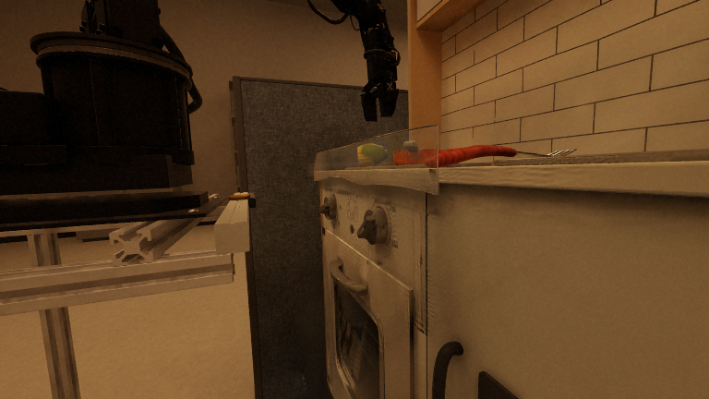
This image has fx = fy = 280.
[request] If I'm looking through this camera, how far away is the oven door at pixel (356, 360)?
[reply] 42.2 cm
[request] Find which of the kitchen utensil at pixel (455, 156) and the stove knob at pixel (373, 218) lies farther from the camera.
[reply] The stove knob
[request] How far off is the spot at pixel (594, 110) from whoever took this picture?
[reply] 34.5 cm
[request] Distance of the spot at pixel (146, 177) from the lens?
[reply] 20.4 cm
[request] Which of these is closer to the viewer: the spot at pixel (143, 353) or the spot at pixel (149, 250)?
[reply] The spot at pixel (149, 250)
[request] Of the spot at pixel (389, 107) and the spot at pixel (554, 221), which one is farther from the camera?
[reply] The spot at pixel (389, 107)
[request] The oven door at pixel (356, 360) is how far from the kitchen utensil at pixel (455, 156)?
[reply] 34.9 cm
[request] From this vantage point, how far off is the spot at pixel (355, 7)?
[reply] 44.6 cm
